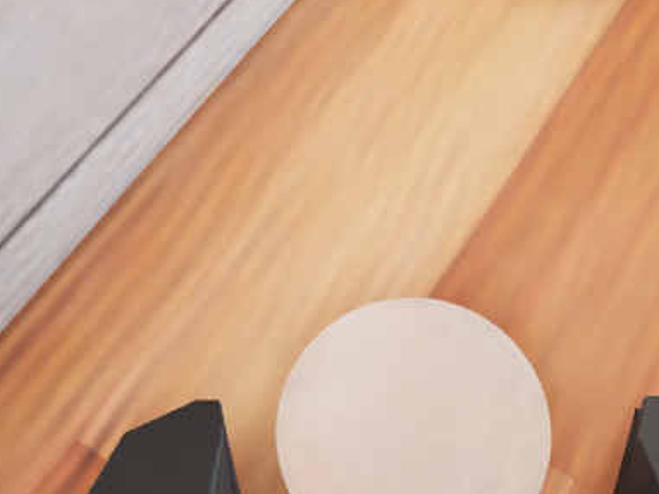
Along the camera's viewing axis, the wooden cylinder at (420, 470) is 89 millimeters out.
Out of the point at (418, 453) and the point at (308, 85), closest to the camera is the point at (418, 453).
The camera sees the point at (305, 482) at a depth of 89 millimeters.
The point at (640, 381) sits 121 millimeters from the camera.
